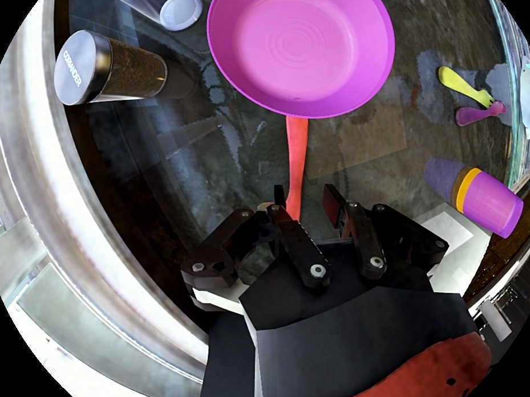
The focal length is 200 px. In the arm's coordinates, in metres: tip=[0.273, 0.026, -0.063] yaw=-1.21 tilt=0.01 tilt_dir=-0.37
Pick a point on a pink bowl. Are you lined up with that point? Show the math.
Pink bowl: pixel (261, 21)
Spot straight below the gripper: (299, 186)
Gap right in the image: about -0.034 m
Gap up in the image: about 0.145 m
Image right, in the arm's axes = (cos(yaw), sin(yaw)) = (cos(-1.21), sin(-1.21)) = (0.353, -0.936)
Image up, in the arm's axes = (-sin(yaw), cos(yaw)) = (0.936, 0.353)
Move = gap right * image right + gap up * image up = -0.034 * (0.353, -0.936) + 0.145 * (0.936, 0.353) = (0.124, 0.083) m
Goal = tip + move = (0.273, 0.026) + (0.124, 0.083) = (0.397, 0.109) m
Distance to move = sqrt(0.124^2 + 0.083^2) = 0.149 m
Lined up (within 0.02 m)? 0.149 >= 0.02, so no
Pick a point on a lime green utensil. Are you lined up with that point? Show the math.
Lime green utensil: pixel (452, 81)
Spot straight below the gripper: (299, 186)
Gap right in the image: about 0.184 m
Gap up in the image: about 0.126 m
Image right, in the arm's axes = (cos(yaw), sin(yaw)) = (cos(-1.21), sin(-1.21)) = (0.353, -0.936)
Image up, in the arm's axes = (-sin(yaw), cos(yaw)) = (0.936, 0.353)
Move = gap right * image right + gap up * image up = 0.184 * (0.353, -0.936) + 0.126 * (0.936, 0.353) = (0.183, -0.128) m
Goal = tip + move = (0.273, 0.026) + (0.183, -0.128) = (0.456, -0.102) m
Distance to move = sqrt(0.183^2 + (-0.128)^2) = 0.223 m
Lined up (within 0.02 m)? 0.223 >= 0.02, so no
